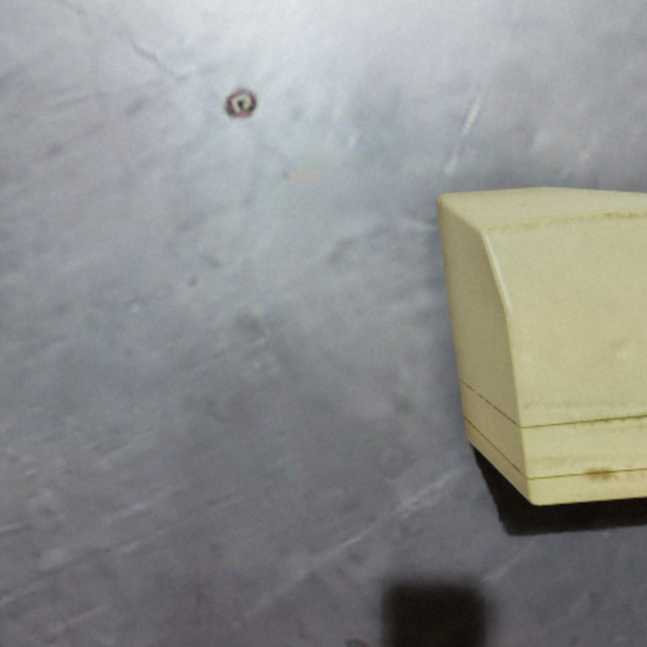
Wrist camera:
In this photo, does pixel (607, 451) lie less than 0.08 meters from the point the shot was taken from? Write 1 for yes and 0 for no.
0
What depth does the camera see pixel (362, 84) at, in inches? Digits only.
8.0
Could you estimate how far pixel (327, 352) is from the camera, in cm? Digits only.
21.3
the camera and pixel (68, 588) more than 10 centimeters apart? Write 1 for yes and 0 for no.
1
